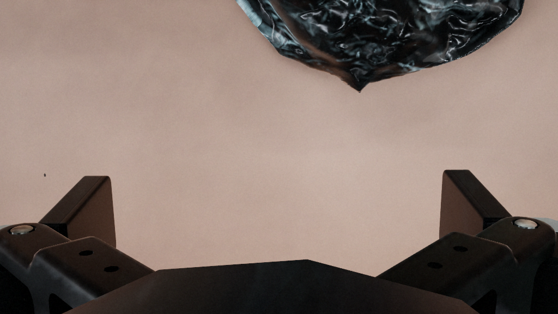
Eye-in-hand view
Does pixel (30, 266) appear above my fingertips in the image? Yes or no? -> no
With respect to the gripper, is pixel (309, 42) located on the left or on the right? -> right
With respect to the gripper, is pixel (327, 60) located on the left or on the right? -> right
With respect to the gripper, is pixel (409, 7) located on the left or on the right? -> right
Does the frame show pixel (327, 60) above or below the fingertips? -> above
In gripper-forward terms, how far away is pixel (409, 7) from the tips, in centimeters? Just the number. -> 39.3
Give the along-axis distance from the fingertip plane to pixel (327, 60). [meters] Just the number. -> 0.420
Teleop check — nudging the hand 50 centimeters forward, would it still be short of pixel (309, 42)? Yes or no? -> no
